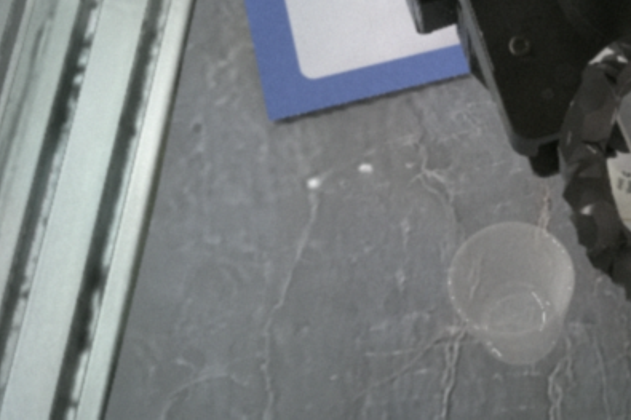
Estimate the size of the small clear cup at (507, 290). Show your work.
Physical size ≈ 4.9 cm
Endpoints: (488, 350), (530, 224)
Size in pixels = √((530 - 488)² + (350 - 224)²) = 133 px
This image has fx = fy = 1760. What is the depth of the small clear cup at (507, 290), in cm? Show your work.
Distance from the camera = focal length · physical size / size in pixels = 1760 · 4.9 / 133 = 64.8 cm
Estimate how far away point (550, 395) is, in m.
0.653
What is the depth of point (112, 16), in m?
0.750
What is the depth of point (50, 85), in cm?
73.6
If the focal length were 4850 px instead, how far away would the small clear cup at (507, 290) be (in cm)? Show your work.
Distance from the camera = focal length · physical size / size in pixels = 4850 · 4.9 / 133 = 178.7 cm
